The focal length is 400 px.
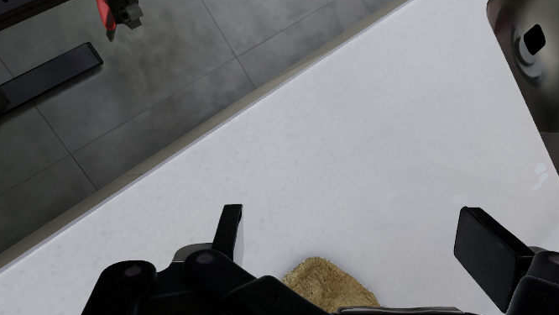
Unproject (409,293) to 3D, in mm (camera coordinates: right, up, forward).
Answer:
(165, -173, 516)

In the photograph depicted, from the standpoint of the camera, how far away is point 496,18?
0.93 m

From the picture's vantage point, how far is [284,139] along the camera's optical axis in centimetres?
45.0

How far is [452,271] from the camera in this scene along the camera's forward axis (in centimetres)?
55.0

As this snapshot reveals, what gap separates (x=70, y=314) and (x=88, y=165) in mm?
869

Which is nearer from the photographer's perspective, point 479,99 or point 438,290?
point 438,290

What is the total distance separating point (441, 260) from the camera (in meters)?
0.54

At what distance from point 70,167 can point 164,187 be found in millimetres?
864

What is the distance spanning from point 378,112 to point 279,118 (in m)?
0.14

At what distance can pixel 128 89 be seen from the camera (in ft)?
3.91

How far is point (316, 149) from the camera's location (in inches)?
18.39

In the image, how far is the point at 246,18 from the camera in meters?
1.36

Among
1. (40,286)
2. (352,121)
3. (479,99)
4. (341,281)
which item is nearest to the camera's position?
(40,286)

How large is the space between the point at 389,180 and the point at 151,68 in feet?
3.07

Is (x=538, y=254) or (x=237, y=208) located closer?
(x=538, y=254)

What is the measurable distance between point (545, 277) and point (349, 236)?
38.1cm

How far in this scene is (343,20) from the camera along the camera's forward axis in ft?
5.04

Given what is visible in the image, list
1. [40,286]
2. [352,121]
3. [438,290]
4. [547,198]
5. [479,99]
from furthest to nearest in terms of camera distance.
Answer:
[547,198]
[479,99]
[438,290]
[352,121]
[40,286]

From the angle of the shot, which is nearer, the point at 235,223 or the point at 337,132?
the point at 235,223

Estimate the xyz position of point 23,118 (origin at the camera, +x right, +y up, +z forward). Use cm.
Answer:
(-68.7, 10.3, 107.3)

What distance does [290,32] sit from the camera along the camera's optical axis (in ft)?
4.71

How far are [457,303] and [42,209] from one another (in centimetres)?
103.1

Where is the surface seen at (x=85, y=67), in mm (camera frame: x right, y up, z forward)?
(-538, 248, 1113)
